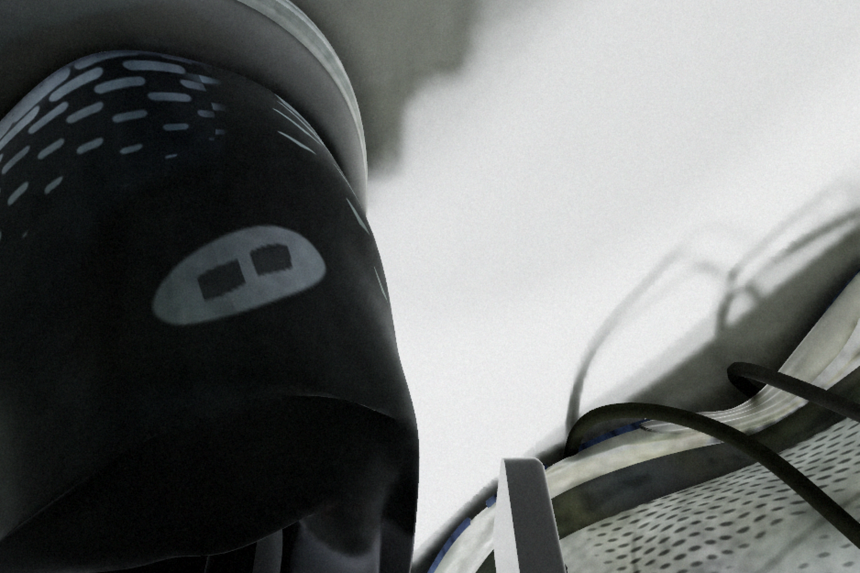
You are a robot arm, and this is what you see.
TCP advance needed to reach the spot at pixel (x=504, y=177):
8 cm
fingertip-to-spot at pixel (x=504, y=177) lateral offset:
right 3 cm
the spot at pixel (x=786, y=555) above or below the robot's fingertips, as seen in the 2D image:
below
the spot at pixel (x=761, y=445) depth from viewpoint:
20 cm
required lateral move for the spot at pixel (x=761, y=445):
right
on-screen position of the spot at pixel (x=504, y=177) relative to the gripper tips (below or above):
above
